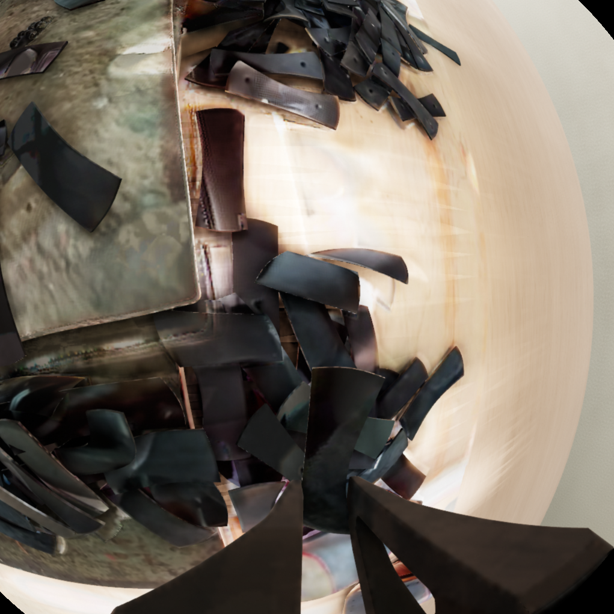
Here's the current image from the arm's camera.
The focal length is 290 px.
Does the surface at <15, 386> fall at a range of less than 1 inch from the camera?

No.

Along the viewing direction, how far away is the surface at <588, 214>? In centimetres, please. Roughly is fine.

Estimated at 53 centimetres.

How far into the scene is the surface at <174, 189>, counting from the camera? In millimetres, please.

That's 71 millimetres.

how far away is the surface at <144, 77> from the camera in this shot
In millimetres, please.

Maybe 62 millimetres.

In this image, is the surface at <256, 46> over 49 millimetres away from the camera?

Yes.

